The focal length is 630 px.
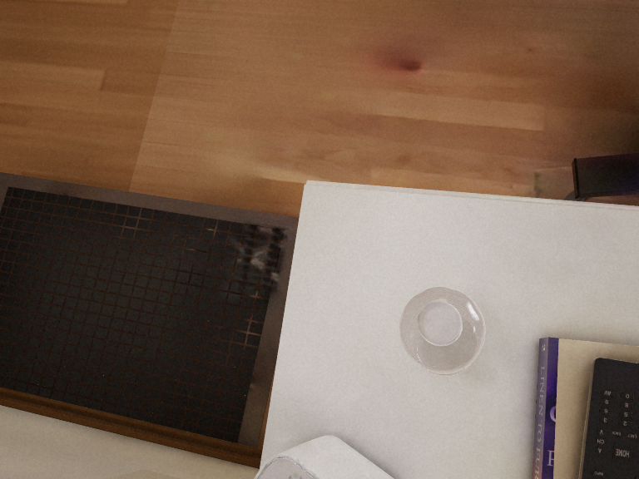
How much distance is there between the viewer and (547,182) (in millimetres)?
1242

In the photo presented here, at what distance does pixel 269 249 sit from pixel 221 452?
41.5 cm

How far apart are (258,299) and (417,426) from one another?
0.746 m

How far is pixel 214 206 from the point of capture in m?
1.374

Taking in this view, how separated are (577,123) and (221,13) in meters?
0.838

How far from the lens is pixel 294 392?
0.628m

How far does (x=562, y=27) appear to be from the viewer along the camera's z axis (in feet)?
4.296

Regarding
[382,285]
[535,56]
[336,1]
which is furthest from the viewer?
[336,1]

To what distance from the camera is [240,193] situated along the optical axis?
1373 millimetres

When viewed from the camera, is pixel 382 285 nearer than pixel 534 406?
No

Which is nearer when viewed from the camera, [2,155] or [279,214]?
[279,214]

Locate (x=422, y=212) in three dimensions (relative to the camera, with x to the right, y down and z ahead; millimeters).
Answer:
(105, -28, 644)

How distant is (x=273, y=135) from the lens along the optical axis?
1.389 metres

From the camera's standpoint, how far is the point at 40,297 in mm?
1413

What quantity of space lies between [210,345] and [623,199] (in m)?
0.865

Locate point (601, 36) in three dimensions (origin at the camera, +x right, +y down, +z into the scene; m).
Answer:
(0.576, -0.416, 1.288)

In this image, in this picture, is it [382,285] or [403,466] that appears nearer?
[403,466]

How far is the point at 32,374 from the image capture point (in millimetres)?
1374

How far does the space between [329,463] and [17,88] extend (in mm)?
1440

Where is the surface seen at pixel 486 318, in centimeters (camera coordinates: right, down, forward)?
(16.1, 7.7, 60.7)

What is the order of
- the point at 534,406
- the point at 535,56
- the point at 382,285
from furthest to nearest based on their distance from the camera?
the point at 535,56, the point at 382,285, the point at 534,406

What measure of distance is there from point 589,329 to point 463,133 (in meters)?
0.778

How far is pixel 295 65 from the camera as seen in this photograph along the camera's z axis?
4.652ft
